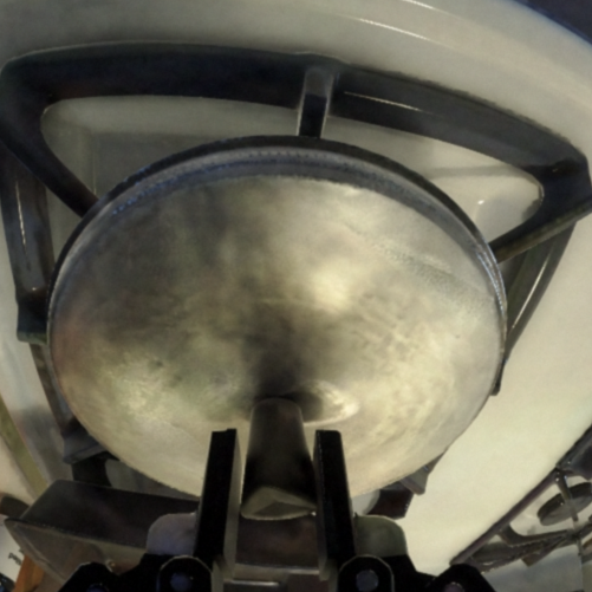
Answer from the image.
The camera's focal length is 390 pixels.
How far is the silver pot lid at (158, 343) to pixel (473, 199)? (Unit: metres) Roughly is fine. Just the number. Answer: 0.16
Does the gap between the lens and pixel (489, 140) exceed 0.2 metres? Answer: no
depth from camera for the silver pot lid at (158, 343)
(Unit: metres) Roughly is fine. Just the number. Answer: 0.10
Can you tell if pixel (307, 108) is closer to the camera than pixel (473, 199)? Answer: yes
Checking: how far is pixel (184, 235) from my camera right now? (Unit: metres) Roughly is fine. Just the number. Answer: 0.09
